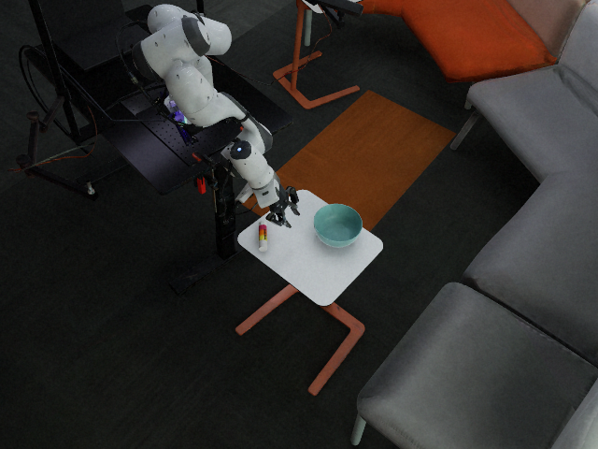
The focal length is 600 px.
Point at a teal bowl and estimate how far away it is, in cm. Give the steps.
Pixel: (343, 225)
Edge pixels: (313, 225), (362, 225)
Size in pixels = 362 - 313 = 49 px
Real size ~ 16.9 cm
Distance from the camera = focal length * real size / size in pixels = 600 * 16.9 / 49 = 206.9 cm
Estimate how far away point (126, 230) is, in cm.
287.6
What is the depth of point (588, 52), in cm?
301.5
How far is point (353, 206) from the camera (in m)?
3.045
